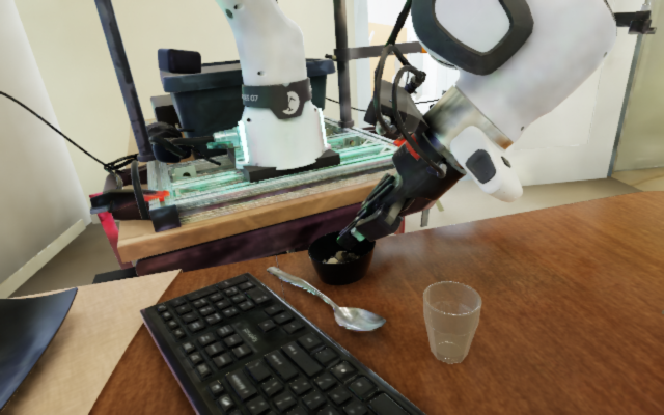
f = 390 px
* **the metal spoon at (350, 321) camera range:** 42 centimeters
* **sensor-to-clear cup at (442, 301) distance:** 38 centimeters
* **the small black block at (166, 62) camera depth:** 83 centimeters
